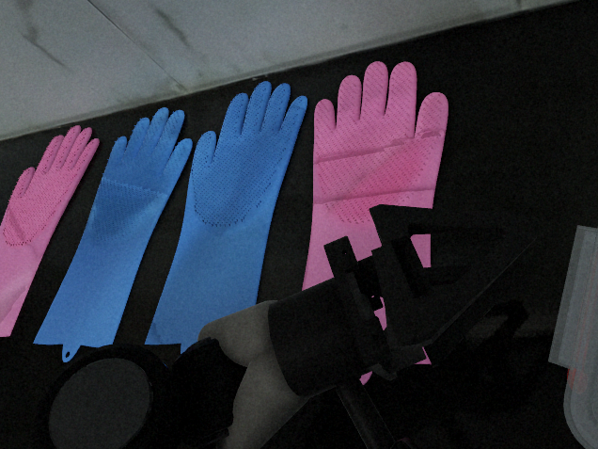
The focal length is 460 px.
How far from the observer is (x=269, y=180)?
504mm

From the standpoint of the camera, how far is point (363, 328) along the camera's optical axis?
218mm

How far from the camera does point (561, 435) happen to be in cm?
28.3

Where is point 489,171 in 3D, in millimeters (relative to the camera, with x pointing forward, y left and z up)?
(381, -168, 46)

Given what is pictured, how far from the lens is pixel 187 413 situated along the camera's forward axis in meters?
0.287

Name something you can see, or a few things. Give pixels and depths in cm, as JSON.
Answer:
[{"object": "blue rubber glove", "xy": [256, 168], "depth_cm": 52.1}, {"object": "pink rubber glove", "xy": [23, 249], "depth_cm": 69.0}]

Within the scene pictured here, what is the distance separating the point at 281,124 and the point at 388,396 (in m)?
0.324

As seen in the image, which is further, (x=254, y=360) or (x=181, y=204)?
(x=181, y=204)

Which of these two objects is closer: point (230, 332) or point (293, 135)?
point (230, 332)

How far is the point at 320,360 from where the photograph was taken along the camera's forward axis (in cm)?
24.7

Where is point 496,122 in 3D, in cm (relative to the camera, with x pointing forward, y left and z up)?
(39.7, -18.4, 9.4)

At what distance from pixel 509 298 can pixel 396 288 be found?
0.174 metres

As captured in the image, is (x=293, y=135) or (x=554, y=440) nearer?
(x=554, y=440)

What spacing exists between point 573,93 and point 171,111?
1.721 feet

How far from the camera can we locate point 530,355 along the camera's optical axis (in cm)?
31.0

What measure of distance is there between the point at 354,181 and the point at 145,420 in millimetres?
270

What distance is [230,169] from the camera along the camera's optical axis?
54.1cm

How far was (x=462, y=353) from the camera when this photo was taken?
33.5 centimetres
